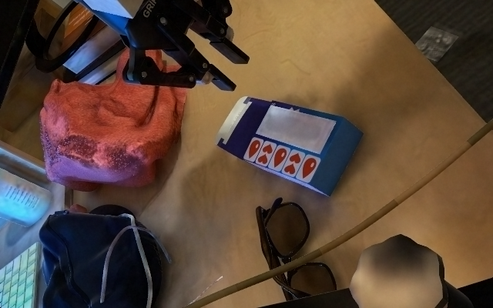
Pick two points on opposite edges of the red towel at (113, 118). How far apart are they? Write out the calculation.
True size ≈ 19.7 cm
Edge pixels: (40, 125), (183, 112)
Size in the image = √((183 - 40)² + (125 - 112)²) = 144 px
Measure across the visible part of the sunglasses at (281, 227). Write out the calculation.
True size ≈ 5.7 cm
Edge pixels: (272, 204), (293, 256)
Size in the image = √((293 - 272)² + (256 - 204)²) = 56 px
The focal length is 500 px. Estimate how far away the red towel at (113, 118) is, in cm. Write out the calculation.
Depth = focal length × true size / size in the image = 500 × 19.7 / 144 = 68.4 cm
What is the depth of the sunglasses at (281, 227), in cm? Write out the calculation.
Depth = focal length × true size / size in the image = 500 × 5.7 / 56 = 50.9 cm
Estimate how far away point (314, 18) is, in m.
0.63
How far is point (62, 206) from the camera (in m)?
0.80
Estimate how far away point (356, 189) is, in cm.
46.6
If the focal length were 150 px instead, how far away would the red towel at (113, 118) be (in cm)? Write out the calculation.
Depth = focal length × true size / size in the image = 150 × 19.7 / 144 = 20.5 cm
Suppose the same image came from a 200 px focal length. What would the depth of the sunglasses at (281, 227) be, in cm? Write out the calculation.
Depth = focal length × true size / size in the image = 200 × 5.7 / 56 = 20.4 cm
